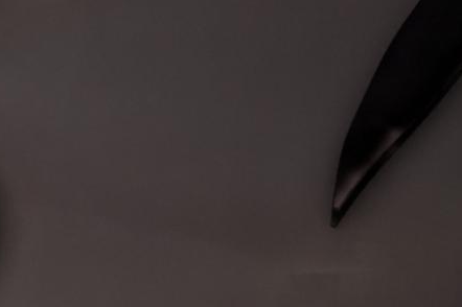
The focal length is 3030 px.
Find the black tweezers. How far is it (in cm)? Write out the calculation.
Location: (435, 48)
Opposite edges: (386, 50), (446, 93)
Span in pixels = sqrt((446 - 386)^2 + (93 - 50)^2) = 74 px
Physical span: about 1.4 cm
Distance = focal length * physical span / span in pixels = 3030 * 1.4 / 74 = 57.3 cm
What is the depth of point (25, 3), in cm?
59.2
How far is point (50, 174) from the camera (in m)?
0.565
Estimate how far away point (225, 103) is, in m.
0.577
